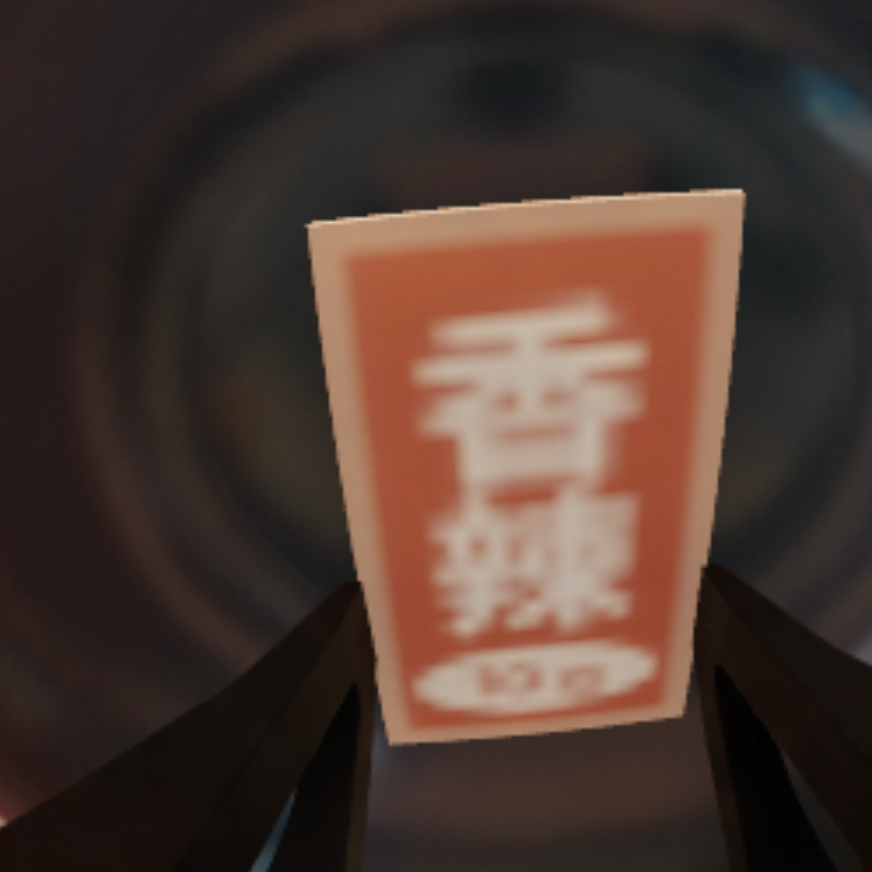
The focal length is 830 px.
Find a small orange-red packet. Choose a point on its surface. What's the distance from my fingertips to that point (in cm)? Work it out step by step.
Where the fingertips would meet: at (533, 607), depth ≈ 11.5 cm
Small orange-red packet: at (478, 467), depth ≈ 10.2 cm
Forward = object depth - fingertip depth = 10.2 - 11.5 = -1.3 cm
Right of the fingertips ≈ -0.7 cm
Down from the fingertips ≈ -2.1 cm
Distance = √(forward² + right² + down²) = √((-1.3)² + (-0.7)² + (-2.1)²) = 2.6 cm
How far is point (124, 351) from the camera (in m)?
0.127
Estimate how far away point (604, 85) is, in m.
0.109
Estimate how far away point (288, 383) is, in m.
0.130
